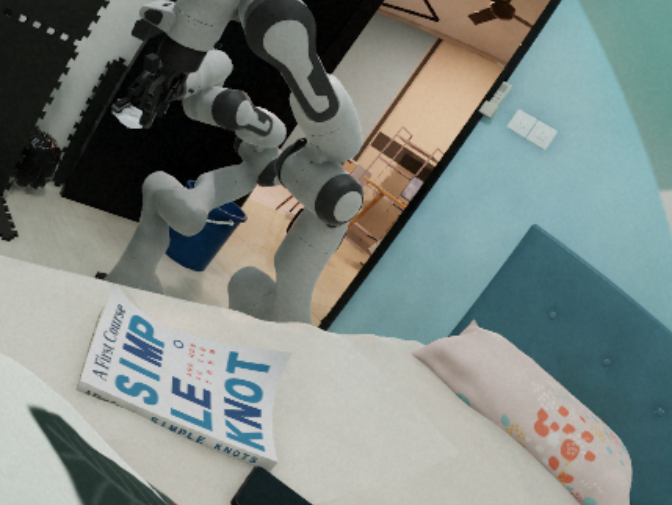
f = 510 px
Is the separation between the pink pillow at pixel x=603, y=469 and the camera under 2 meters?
Yes
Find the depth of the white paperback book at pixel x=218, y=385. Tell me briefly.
I'd say 0.51 meters.
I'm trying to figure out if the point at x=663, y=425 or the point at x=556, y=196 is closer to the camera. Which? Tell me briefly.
Going with the point at x=663, y=425.
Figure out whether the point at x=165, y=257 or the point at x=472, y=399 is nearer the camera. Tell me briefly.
the point at x=472, y=399
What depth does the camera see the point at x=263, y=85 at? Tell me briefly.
2.20 meters or so.
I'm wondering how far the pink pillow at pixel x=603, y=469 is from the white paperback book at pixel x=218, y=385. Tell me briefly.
Roughly 0.93 meters.
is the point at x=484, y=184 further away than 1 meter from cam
Yes
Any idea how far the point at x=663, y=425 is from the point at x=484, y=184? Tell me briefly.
About 1.03 meters.
